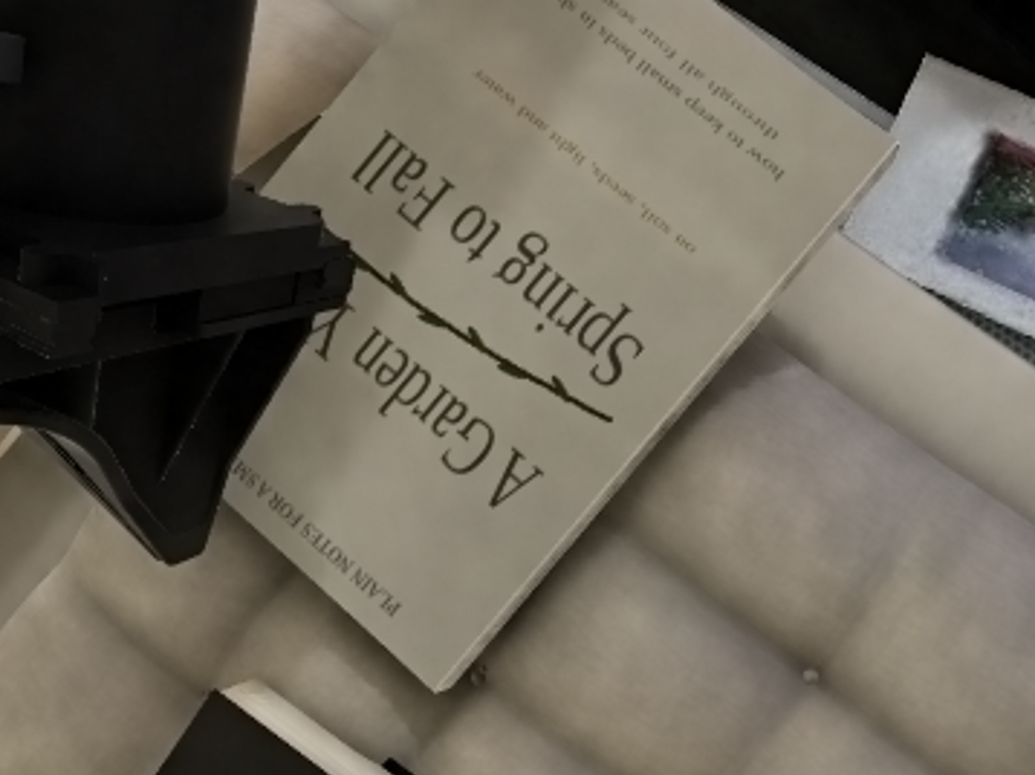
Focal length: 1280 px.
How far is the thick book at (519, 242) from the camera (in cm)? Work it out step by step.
Physical size ≈ 20.4 cm
Endpoints: (271, 540), (716, 6)
Size in the image = √((716 - 271)² + (540 - 6)²) = 695 px
Distance = focal length · physical size / size in the image = 1280 · 20.4 / 695 = 37.6 cm
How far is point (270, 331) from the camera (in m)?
0.305
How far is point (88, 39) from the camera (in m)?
0.226
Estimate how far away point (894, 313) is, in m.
0.439
